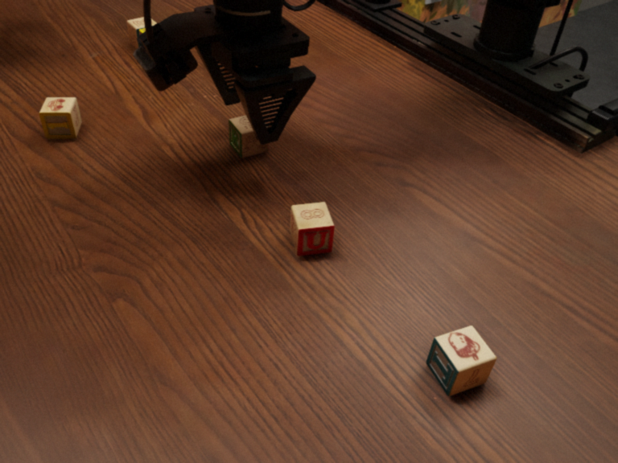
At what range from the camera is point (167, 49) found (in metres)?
0.452

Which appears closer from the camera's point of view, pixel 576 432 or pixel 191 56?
pixel 576 432

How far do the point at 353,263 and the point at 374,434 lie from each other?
151mm

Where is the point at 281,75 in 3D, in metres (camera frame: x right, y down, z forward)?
(-0.023, -0.128, 0.481)

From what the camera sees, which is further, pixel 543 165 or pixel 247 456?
pixel 543 165

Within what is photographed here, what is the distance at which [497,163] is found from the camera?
23.54 inches

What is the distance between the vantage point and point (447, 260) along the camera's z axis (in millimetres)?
489

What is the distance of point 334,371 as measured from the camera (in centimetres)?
40.1

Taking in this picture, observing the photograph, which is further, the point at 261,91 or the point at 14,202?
the point at 14,202

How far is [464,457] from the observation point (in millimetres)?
360

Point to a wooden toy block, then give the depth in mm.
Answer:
(458,362), 376 mm

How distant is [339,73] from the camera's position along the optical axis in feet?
2.375

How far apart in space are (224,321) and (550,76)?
0.456 metres

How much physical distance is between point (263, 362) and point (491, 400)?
154mm

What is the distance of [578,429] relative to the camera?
379 millimetres

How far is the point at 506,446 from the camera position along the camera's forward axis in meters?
0.367

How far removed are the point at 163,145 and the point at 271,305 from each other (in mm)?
235

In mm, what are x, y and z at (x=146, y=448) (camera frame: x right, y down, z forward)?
(-98, 131, 353)
